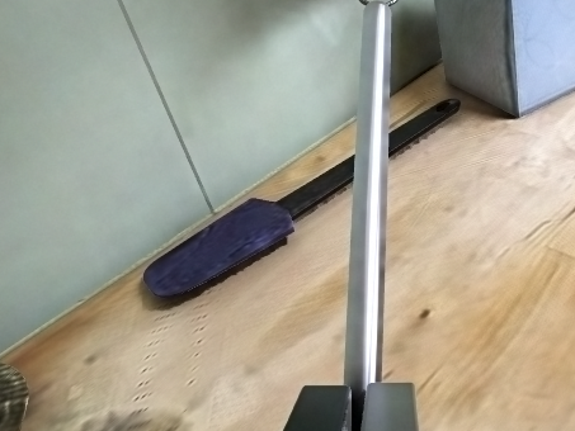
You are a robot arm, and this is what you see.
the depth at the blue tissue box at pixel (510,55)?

About 435 mm from the camera.

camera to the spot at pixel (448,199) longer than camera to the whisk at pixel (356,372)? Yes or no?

Yes.

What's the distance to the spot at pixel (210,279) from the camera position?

It's about 402 mm away.

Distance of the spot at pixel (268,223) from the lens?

Estimated at 429 mm.

